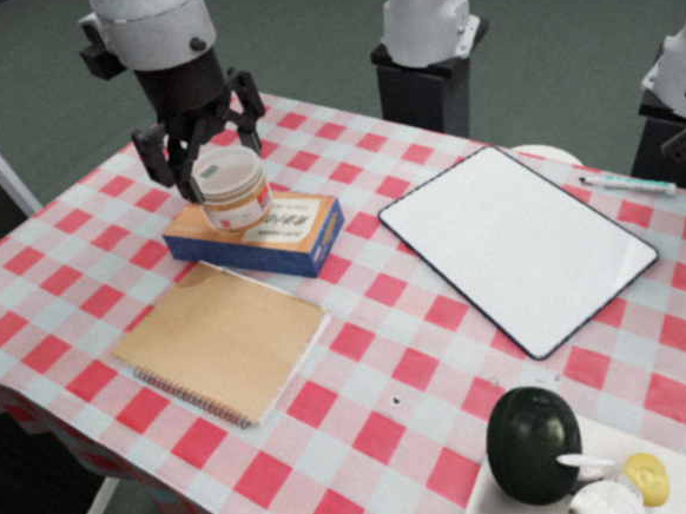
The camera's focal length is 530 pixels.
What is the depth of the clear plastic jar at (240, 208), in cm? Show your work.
Real size ≈ 7.8 cm
Edge pixels: (209, 224), (272, 194)
Size in the image = √((272 - 209)² + (224 - 194)²) = 70 px
Distance from the camera = focal length × real size / size in the image = 530 × 7.8 / 70 = 59.1 cm
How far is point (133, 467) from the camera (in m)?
0.539
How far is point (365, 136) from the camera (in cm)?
87.2
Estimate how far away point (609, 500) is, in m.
0.376
